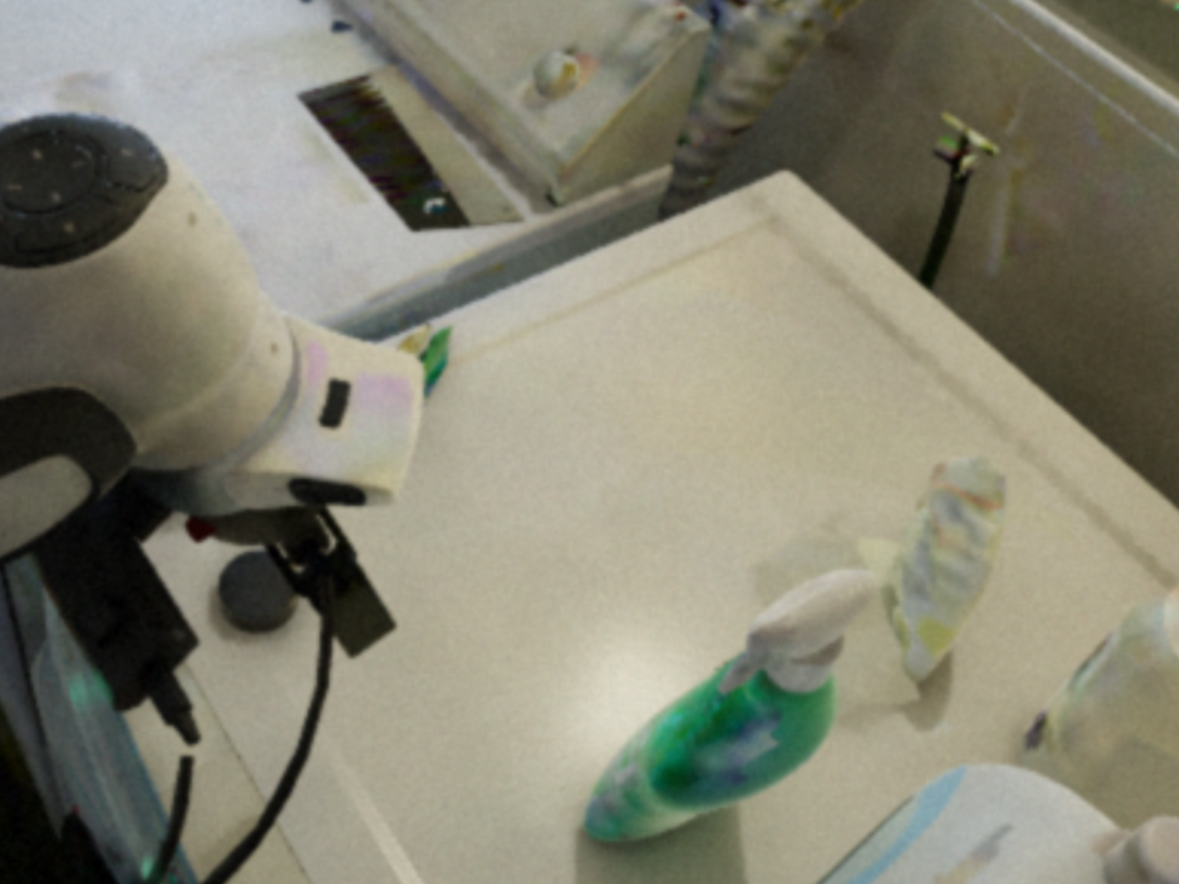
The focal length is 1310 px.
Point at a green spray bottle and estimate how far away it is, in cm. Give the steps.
Position in the image: (714, 733)
Edges: (672, 701), (743, 798)
Span in pixels = sqrt((743 - 672)^2 + (798 - 701)^2) = 120 px
Actual span: about 5.7 cm
Depth = focal length * actual span / span in pixels = 1310 * 5.7 / 120 = 62.2 cm
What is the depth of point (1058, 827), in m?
0.549
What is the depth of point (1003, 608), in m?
0.877
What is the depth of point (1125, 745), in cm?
71.7
